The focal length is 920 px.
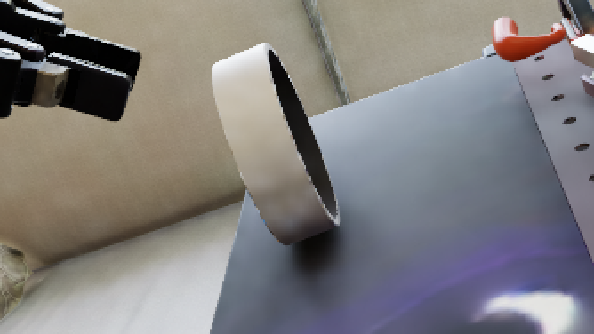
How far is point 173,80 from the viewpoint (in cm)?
135.9

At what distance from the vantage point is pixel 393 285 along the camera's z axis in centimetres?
35.0

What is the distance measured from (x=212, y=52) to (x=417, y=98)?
2.884ft

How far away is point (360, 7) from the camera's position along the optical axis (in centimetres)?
126.5

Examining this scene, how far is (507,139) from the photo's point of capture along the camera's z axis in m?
0.415

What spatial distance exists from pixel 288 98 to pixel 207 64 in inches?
36.67

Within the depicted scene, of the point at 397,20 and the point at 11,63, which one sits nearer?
the point at 11,63

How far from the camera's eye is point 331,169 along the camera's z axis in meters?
0.462

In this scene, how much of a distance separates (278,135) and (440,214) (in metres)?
0.077

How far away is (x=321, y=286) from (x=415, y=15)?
3.015 ft

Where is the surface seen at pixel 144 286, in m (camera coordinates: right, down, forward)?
(-0.202, 0.159, 1.225)

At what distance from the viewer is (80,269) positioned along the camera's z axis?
4.641 ft

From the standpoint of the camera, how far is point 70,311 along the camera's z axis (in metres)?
1.253

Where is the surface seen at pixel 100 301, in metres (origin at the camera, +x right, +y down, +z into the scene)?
(-0.265, 0.181, 1.243)

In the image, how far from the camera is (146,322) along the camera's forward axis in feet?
3.663

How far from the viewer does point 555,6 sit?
1196mm

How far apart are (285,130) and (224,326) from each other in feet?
0.273

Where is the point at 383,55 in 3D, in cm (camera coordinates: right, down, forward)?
(11.9, -15.4, 126.7)

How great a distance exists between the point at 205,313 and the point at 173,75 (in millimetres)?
423
